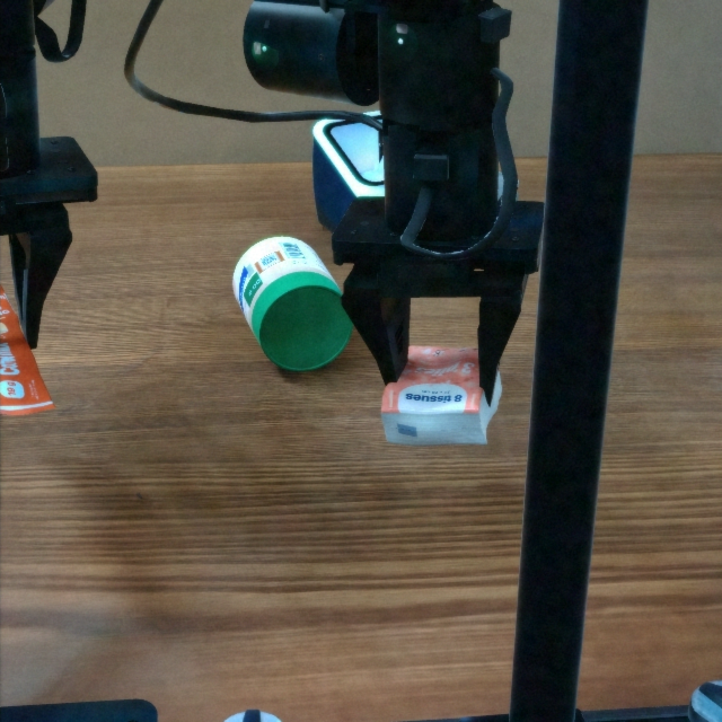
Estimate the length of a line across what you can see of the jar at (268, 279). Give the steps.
True size ≈ 6.4 cm
Edges: (235, 299), (315, 253)
Size in pixels = √((315 − 235)² + (299 − 253)²) = 92 px
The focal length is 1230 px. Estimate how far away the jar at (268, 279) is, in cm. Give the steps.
Depth = focal length × true size ÷ size in pixels = 1230 × 6.4 ÷ 92 = 85.6 cm
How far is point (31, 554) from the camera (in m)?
0.653
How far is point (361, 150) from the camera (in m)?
1.017
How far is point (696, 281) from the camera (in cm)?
95.8
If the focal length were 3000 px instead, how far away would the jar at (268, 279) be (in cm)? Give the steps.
Depth = focal length × true size ÷ size in pixels = 3000 × 6.4 ÷ 92 = 208.7 cm
